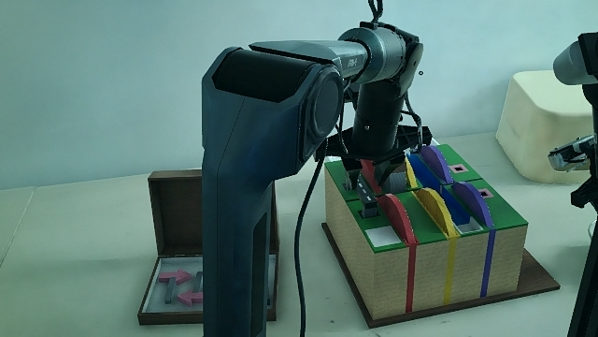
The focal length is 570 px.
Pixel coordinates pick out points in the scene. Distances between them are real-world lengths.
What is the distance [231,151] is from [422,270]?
17.99 inches

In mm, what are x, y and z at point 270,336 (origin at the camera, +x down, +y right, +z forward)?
(236, -40, 802)

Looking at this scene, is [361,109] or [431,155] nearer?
[361,109]

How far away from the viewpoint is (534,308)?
2.709ft

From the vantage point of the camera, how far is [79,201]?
3.739 ft

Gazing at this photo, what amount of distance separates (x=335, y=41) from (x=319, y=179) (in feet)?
2.124

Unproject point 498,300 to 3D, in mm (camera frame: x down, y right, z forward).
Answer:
(194, 293, 837)

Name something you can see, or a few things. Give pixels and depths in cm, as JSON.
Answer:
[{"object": "yellow slab", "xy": [433, 197], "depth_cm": 80.6}, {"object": "purple slab", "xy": [443, 171], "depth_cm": 89.8}, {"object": "red slab", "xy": [398, 217], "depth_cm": 78.6}, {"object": "straight bridge", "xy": [369, 209], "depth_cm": 81.6}, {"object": "arrow", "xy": [187, 300], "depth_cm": 84.8}]

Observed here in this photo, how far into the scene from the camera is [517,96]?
1175 mm

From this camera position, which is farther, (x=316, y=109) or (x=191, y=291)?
(x=191, y=291)

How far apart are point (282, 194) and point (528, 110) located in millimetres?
507

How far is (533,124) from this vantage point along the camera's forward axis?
3.597 feet

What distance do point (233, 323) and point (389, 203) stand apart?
40.8cm

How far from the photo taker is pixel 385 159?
30.05 inches

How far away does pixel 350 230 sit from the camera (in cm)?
85.6

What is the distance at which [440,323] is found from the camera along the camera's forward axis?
80.9 cm

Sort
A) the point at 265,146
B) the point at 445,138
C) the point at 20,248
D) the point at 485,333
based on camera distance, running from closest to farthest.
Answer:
the point at 265,146 → the point at 485,333 → the point at 20,248 → the point at 445,138

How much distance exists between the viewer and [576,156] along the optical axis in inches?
35.12
